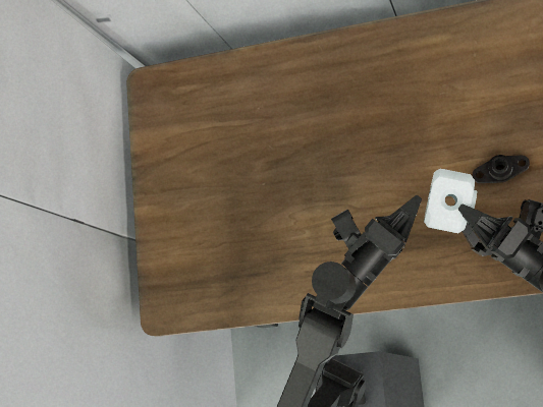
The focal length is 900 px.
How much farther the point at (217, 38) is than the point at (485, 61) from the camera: 0.32 m.
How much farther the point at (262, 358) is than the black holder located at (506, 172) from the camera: 0.87 m.
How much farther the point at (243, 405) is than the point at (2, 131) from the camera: 1.00 m.
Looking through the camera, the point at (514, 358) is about 2.38 m away.
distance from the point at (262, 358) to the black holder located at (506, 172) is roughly 1.11 m
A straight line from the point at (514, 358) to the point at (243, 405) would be 0.75 m long.
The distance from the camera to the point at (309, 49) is 1.89 m.
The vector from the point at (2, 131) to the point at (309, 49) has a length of 0.67 m.
